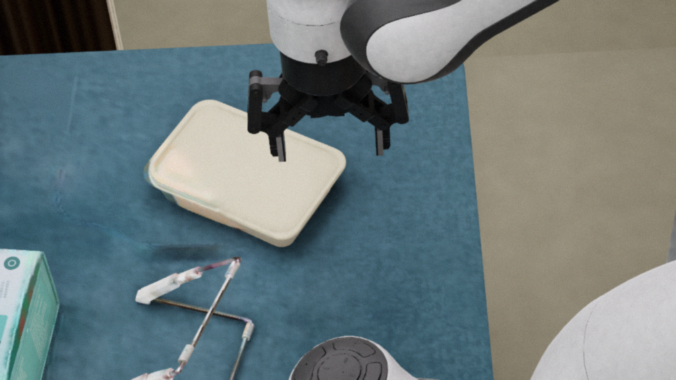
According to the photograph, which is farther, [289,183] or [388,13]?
[289,183]

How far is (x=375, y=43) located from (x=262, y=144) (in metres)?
0.610

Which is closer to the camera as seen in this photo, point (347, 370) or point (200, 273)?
point (347, 370)

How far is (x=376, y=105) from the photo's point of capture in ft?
5.032

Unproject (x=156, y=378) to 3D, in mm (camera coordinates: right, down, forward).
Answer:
(-178, 184, 1624)

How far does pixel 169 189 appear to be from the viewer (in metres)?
1.827

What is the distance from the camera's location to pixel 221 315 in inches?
69.50

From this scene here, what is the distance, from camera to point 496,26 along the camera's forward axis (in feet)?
4.145

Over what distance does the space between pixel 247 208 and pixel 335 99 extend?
0.353 metres

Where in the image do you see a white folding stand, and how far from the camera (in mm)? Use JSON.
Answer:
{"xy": [162, 285], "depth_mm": 1741}

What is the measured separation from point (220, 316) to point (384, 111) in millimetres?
358

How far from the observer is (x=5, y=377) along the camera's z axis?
1.623 meters

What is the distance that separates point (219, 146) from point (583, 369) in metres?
0.951

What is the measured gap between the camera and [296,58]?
1418mm

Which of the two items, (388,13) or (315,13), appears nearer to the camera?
(388,13)

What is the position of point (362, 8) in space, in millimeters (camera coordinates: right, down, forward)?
(18, -139, 1269)

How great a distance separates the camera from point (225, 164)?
1.851m

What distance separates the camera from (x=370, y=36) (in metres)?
1.270
